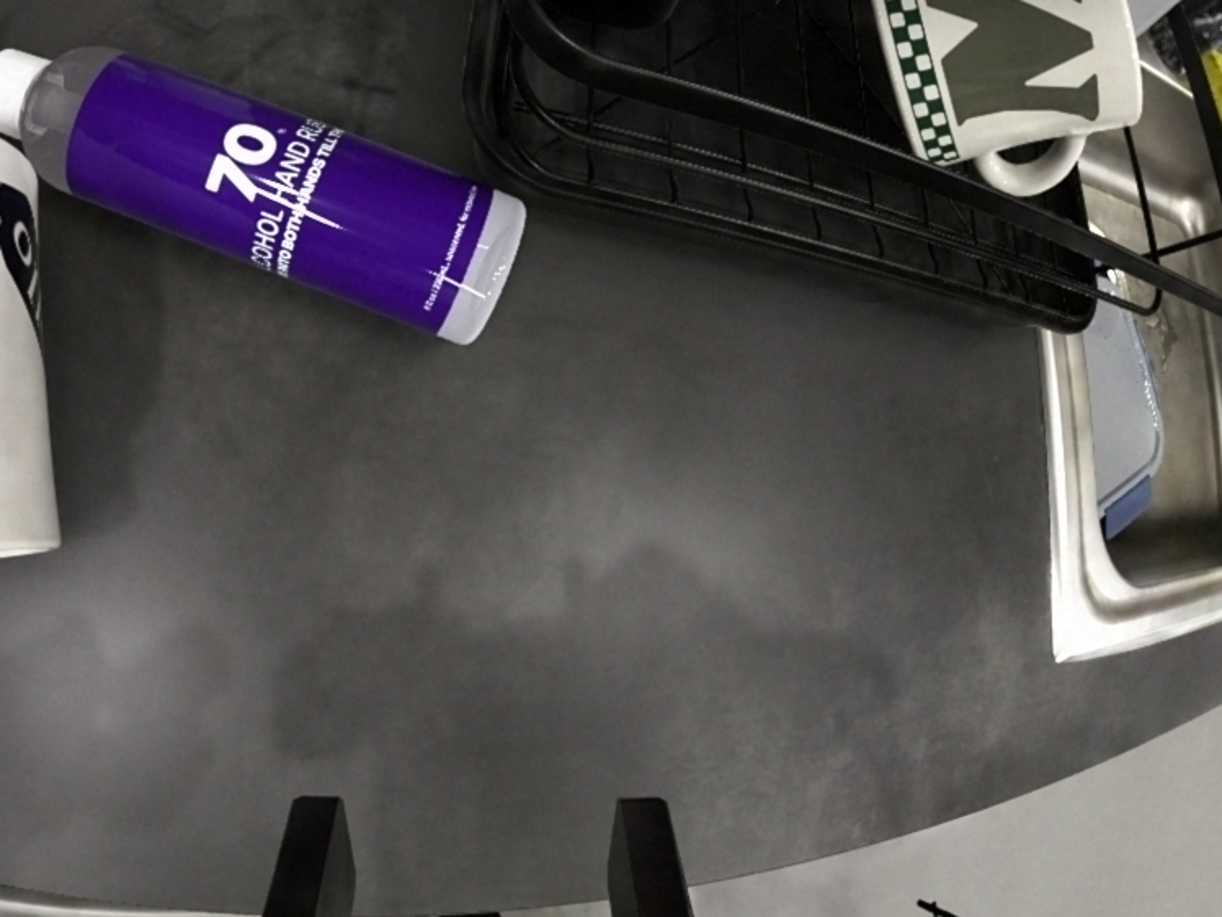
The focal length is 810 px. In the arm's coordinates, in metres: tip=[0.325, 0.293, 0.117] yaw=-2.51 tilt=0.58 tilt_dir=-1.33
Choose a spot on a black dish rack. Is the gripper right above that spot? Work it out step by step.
Black dish rack: at (521, 7)
Where the gripper would land: (378, 678)
Error right in the image: about 0.011 m
Error up in the image: about 0.146 m
Image right, in the arm's axes = (cos(yaw), sin(yaw)) = (cos(-2.51), sin(-2.51)) = (-0.807, -0.590)
Image up, in the arm's axes = (-sin(yaw), cos(yaw)) = (0.590, -0.807)
Move = error right * image right + error up * image up = 0.011 * (-0.807, -0.590) + 0.146 * (0.590, -0.807) = (0.077, -0.124) m
Goal = tip + move = (0.325, 0.293) + (0.077, -0.124) = (0.402, 0.169) m
Distance to move = sqrt(0.077^2 + (-0.124)^2) = 0.146 m
Lined up (within 0.02 m)? 0.146 >= 0.02, so no
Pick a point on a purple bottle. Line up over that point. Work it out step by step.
Purple bottle: at (451, 280)
Where the gripper would land: (378, 678)
Error right in the image: about 0.013 m
Error up in the image: about 0.113 m
Image right, in the arm's axes = (cos(yaw), sin(yaw)) = (cos(-2.51), sin(-2.51)) = (-0.807, -0.590)
Image up, in the arm's axes = (-sin(yaw), cos(yaw)) = (0.590, -0.807)
Move = error right * image right + error up * image up = 0.013 * (-0.807, -0.590) + 0.113 * (0.590, -0.807) = (0.056, -0.099) m
Goal = tip + move = (0.325, 0.293) + (0.056, -0.099) = (0.381, 0.194) m
Distance to move = sqrt(0.056^2 + (-0.099)^2) = 0.114 m
Lined up before moving (within 0.02 m)? 0.114 >= 0.02, so no
